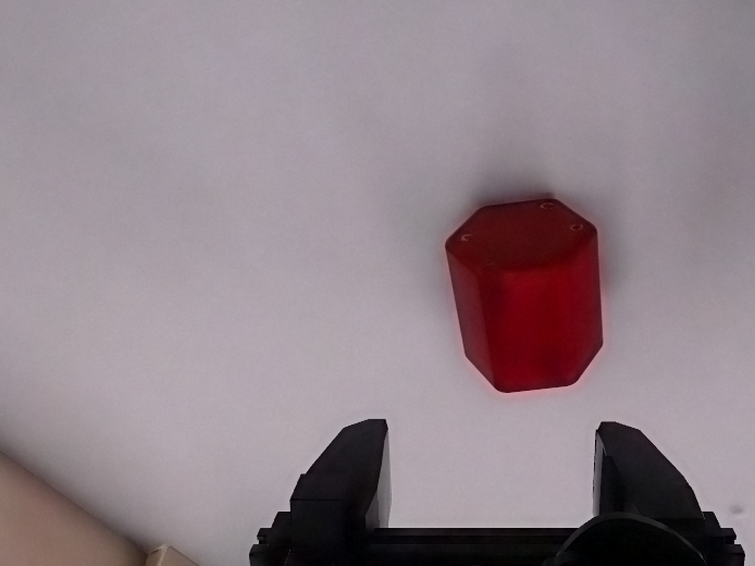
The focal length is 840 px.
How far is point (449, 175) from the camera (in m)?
0.243
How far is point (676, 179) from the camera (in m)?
0.244
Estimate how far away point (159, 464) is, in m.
0.319
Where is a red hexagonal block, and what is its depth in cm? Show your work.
Location: (525, 281)
Edges: (517, 201), (538, 389)
Size in pixels = √((538 − 517)² + (389 − 201)²) = 189 px
True size ≈ 5.4 cm
Distance = focal length × true size / size in pixels = 840 × 5.4 / 189 = 24.0 cm
